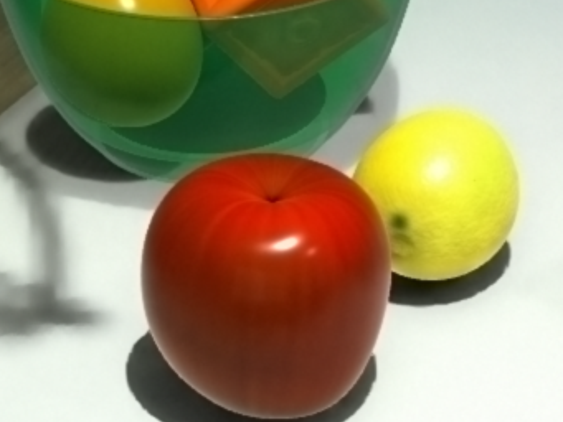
> Say which is nearer to the lens: the red apple located at (x=215, y=271) or point (x=104, y=216).
The red apple located at (x=215, y=271)
> Depth of the yellow lemon located at (x=441, y=167) from the viewer in meters?
Roughly 0.991 meters
> Between the red apple located at (x=215, y=271) and the yellow lemon located at (x=441, y=167), how far is it in meters?
Roughly 0.108 meters
> Camera distance of point (x=294, y=294) in meters?
Roughly 0.912 meters
